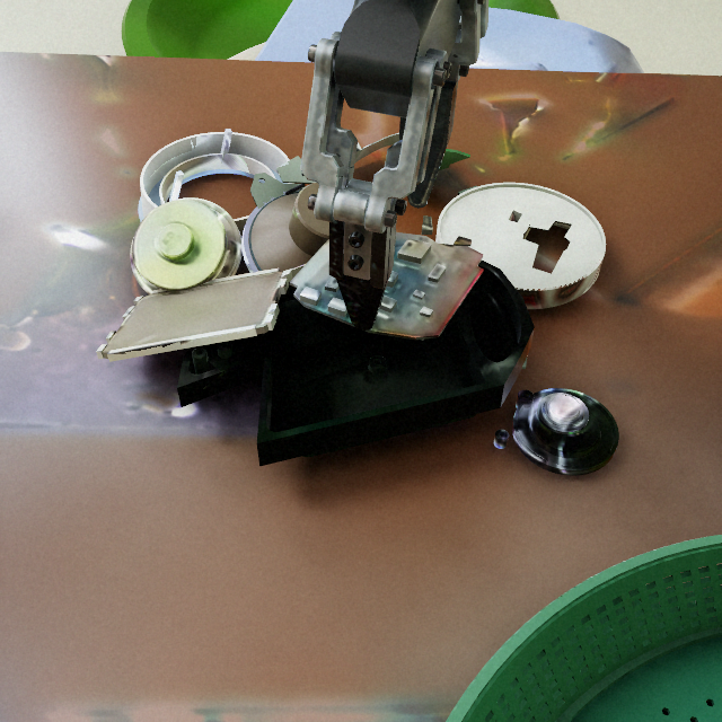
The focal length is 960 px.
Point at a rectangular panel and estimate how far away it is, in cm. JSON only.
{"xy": [234, 316], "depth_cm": 39.5}
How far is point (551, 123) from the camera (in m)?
0.555
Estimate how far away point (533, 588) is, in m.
0.348
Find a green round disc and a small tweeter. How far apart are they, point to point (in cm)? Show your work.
Green round disc: at (185, 246), depth: about 43.6 cm
Small tweeter: at (565, 419), depth: about 38.8 cm
Difference across the image: about 17.9 cm
Depth difference = 43.6 - 38.8 = 4.8 cm
Distance = sqrt(difference across the image^2 + depth difference^2) = sqrt(17.9^2 + 4.8^2) = 18.5 cm
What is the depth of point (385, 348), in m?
0.403
